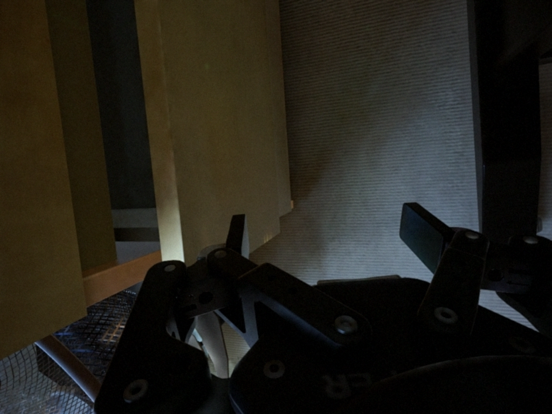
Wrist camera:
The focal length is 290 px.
Lateral offset direction of point x=506, y=105 relative to the TCP: left or right? Use a full sentence.
Horizontally, point x=506, y=105 is offset from the gripper to the right.

how far left or right do the fingers have to go to be in line with the wire basket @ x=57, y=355
Use a full sentence.
Measured left/right from the fingertips, the wire basket sits 20.4 centimetres left.

How deep is the wire basket relative to the fingertips, in the gripper's pointing direction? Use a full sentence.
The forward distance from the fingertips along the gripper's pointing direction to the wire basket is 2.8 centimetres.

